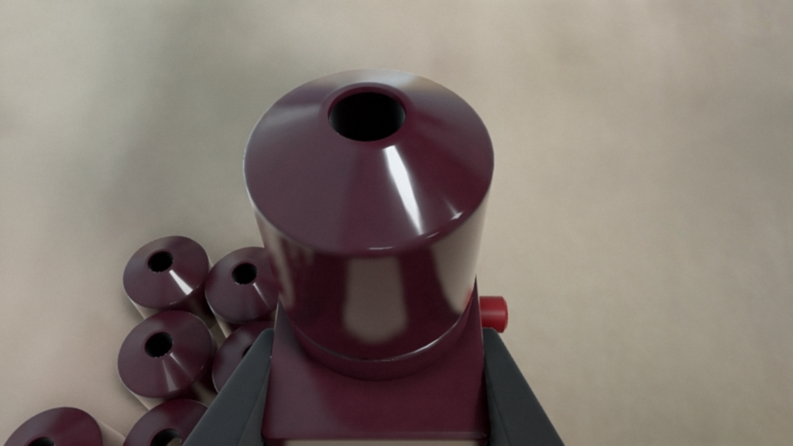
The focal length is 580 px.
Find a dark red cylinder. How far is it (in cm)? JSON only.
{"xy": [384, 224], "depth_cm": 6.0}
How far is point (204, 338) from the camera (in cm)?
18.6
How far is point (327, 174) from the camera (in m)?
0.061
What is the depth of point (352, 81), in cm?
6.7
